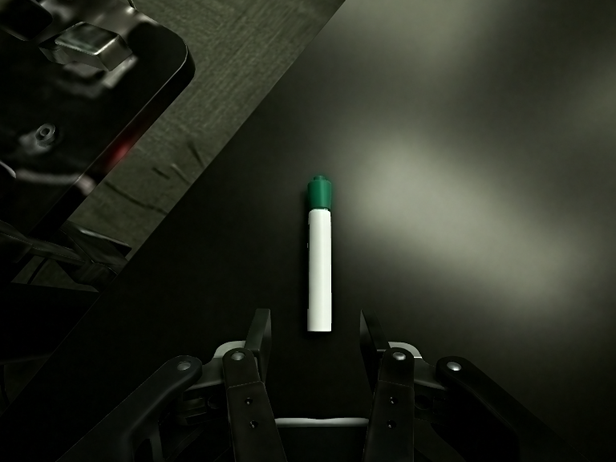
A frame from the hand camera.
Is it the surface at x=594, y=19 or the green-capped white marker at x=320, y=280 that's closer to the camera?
The green-capped white marker at x=320, y=280 is closest.
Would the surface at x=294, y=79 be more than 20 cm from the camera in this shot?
Yep
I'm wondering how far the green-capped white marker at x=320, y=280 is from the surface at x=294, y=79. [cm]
19.1 cm or so.
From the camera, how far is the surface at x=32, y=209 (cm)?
That's 23.2 cm.
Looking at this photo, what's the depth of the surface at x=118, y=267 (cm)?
The camera is 29.4 cm from the surface at x=118, y=267.
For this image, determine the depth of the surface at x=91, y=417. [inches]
Its depth is about 9.4 in.
